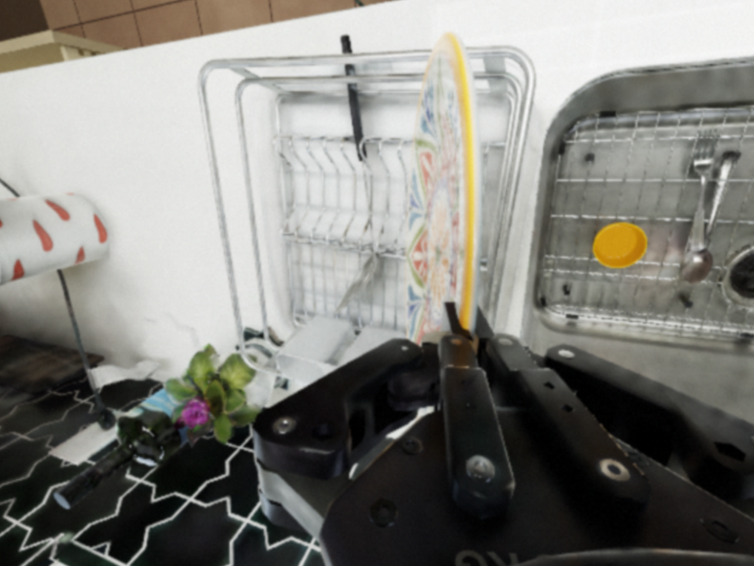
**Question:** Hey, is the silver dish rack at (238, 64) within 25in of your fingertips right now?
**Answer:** Yes.

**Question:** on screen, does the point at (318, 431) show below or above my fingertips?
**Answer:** Below.

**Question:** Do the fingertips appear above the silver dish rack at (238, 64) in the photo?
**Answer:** No.

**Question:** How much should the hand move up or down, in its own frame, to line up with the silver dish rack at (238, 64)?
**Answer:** 6.2in up.

